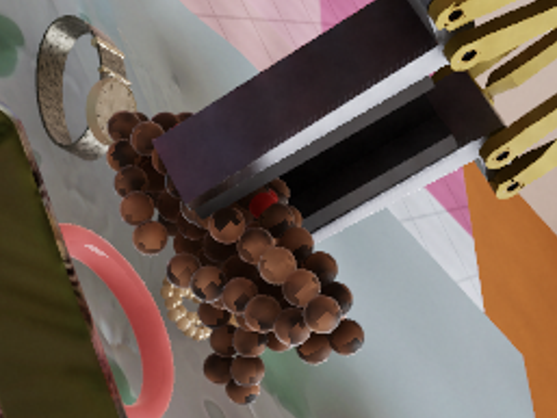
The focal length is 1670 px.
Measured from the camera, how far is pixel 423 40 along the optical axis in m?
0.407

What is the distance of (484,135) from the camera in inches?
17.62

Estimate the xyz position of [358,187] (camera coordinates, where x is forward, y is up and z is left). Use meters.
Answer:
(0.442, 0.006, -0.021)

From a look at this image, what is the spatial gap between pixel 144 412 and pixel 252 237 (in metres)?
0.218

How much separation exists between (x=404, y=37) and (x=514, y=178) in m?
0.072

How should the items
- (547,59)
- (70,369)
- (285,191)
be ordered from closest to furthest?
(285,191) → (547,59) → (70,369)

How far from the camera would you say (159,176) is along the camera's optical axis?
439 mm

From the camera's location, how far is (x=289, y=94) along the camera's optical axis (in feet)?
1.356

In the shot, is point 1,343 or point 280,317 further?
point 1,343

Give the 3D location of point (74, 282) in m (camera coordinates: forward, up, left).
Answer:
(0.558, -0.025, 0.068)

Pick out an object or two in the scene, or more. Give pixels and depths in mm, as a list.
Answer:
- wristwatch (53, 63): 694 mm
- pink bangle (96, 258): 646 mm

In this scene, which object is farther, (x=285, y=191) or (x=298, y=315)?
(x=285, y=191)

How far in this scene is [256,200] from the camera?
42.1 centimetres

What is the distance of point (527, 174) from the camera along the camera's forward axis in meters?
0.464

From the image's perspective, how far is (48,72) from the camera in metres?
0.691

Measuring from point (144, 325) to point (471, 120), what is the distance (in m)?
0.239

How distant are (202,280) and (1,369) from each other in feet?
0.578

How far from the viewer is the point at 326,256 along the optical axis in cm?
41.7
